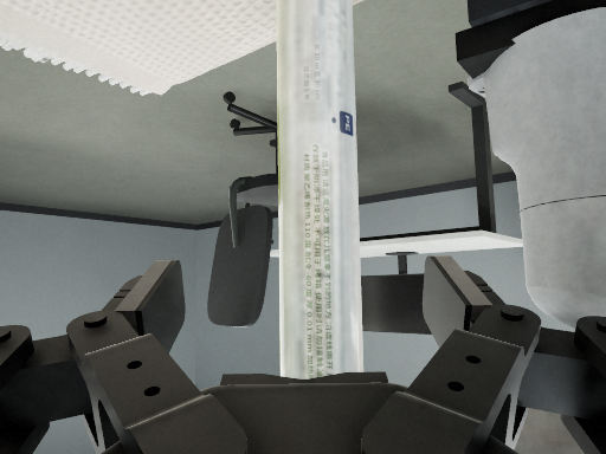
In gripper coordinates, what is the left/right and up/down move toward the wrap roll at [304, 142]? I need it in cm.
right: 0.1cm; up: 3.6cm
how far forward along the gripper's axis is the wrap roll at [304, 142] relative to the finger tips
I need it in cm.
7.2cm
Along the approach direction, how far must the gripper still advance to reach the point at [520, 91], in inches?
10.7in
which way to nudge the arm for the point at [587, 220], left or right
right
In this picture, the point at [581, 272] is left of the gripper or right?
right
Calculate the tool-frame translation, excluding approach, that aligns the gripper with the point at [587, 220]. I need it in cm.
right: 21.4cm; down: 3.7cm
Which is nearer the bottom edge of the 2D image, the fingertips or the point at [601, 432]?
the point at [601, 432]
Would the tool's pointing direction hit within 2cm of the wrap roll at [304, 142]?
no
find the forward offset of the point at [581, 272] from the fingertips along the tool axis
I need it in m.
0.184m
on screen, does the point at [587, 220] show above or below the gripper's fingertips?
above
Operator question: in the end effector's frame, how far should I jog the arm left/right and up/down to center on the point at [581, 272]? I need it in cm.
right: 20.9cm; down: 7.4cm
